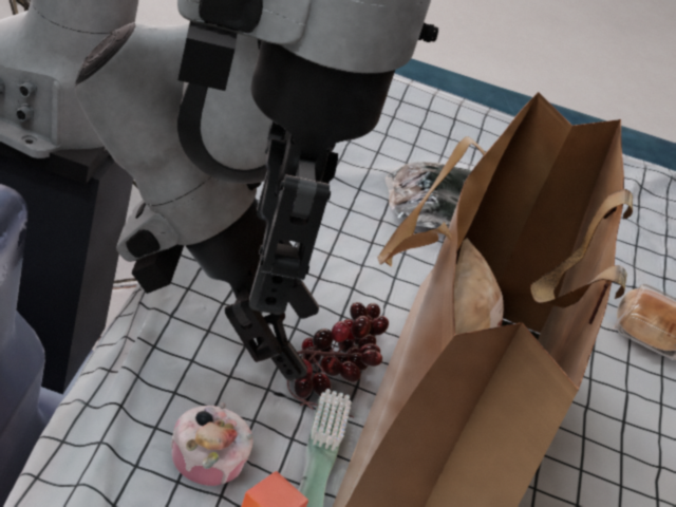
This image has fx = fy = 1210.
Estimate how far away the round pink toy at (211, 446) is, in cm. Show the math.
Actual size ≈ 7.0 cm
Opposite edges: (181, 416), (239, 474)
Apparent size = √((239 − 181)² + (474 − 416)²) = 82 px
Depth = focal length × actual size ÷ apparent size = 1210 × 7.0 ÷ 82 = 103.3 cm
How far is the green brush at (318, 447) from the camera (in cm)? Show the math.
Actual size ≈ 2.8 cm
Opposite edges: (307, 445), (337, 452)
Apparent size = √((337 − 307)² + (452 − 445)²) = 31 px
Depth = focal length × actual size ÷ apparent size = 1210 × 2.8 ÷ 31 = 109.3 cm
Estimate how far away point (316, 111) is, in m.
0.643
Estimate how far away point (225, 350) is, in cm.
115.7
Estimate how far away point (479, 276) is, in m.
1.164
